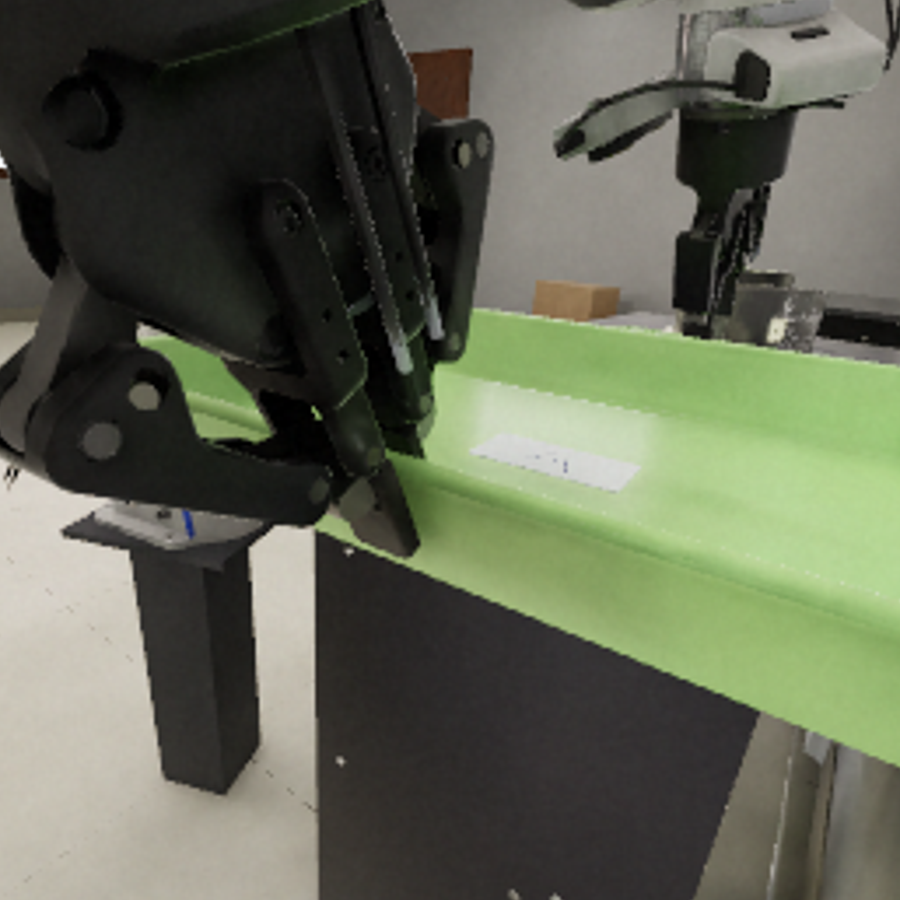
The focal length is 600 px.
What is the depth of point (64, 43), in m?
0.068
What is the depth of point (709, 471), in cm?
28.3
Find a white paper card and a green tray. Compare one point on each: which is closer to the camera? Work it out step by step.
White paper card: pixel (593, 467), depth ≈ 27.5 cm
Green tray: pixel (754, 576), depth ≈ 11.4 cm
Depths: 11.4 < 27.5
Closer: green tray
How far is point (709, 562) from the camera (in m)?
0.118
